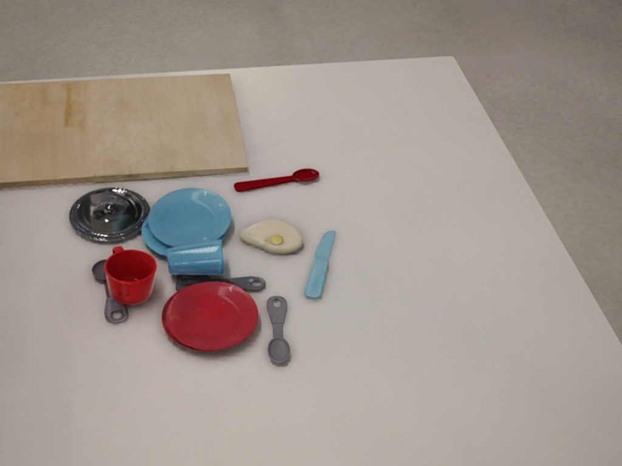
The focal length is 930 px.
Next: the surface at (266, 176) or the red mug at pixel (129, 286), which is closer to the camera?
the red mug at pixel (129, 286)
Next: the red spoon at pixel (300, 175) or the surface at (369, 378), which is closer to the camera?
the surface at (369, 378)
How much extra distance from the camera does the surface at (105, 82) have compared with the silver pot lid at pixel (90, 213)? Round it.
20 centimetres
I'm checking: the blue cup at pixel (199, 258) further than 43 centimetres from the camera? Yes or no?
yes
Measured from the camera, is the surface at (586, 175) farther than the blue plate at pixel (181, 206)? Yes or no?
yes
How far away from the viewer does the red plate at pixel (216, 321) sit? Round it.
101 centimetres
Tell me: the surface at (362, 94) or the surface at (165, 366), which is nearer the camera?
the surface at (165, 366)
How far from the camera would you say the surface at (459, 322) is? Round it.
104 centimetres
